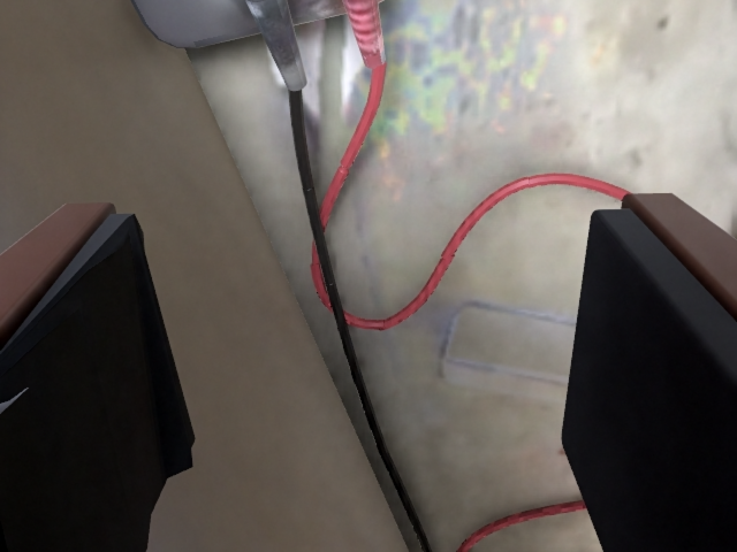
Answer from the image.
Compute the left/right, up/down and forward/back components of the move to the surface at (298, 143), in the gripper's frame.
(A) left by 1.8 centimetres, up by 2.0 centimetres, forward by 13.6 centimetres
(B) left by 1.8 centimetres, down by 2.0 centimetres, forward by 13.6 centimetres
(B) left by 1.8 centimetres, down by 2.0 centimetres, forward by 13.6 centimetres
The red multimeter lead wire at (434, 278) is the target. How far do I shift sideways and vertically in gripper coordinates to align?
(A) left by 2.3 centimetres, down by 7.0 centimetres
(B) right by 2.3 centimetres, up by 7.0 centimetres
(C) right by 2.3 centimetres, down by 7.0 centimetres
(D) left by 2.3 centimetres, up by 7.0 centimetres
(C) right by 2.3 centimetres, down by 7.0 centimetres
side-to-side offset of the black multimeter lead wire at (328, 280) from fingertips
Left by 1.2 centimetres.
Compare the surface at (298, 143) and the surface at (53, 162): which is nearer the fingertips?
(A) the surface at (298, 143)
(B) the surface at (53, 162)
(B) the surface at (53, 162)
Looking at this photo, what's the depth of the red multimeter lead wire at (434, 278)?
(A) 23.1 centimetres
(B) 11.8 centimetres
(A) 23.1 centimetres
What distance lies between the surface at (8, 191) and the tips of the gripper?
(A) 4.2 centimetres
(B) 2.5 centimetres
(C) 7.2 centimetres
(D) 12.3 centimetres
(C) 7.2 centimetres
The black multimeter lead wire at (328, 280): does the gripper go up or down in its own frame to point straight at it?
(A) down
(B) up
(A) down
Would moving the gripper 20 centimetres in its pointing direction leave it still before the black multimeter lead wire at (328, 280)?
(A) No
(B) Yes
(A) No
